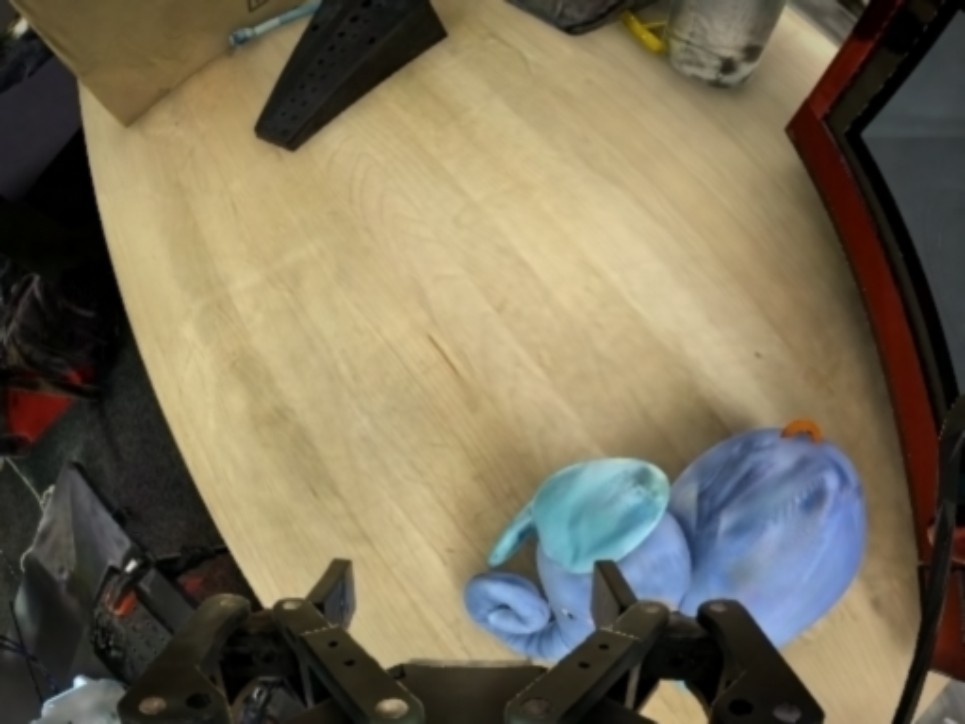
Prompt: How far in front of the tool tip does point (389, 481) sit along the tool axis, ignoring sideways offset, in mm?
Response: 164 millimetres

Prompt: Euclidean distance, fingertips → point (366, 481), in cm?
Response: 18.3 centimetres

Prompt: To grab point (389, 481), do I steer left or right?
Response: left

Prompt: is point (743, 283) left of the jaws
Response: no

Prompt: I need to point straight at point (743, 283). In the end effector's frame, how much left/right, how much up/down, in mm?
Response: right: 209 millimetres / up: 142 millimetres

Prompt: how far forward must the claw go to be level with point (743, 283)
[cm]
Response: 17.7 centimetres

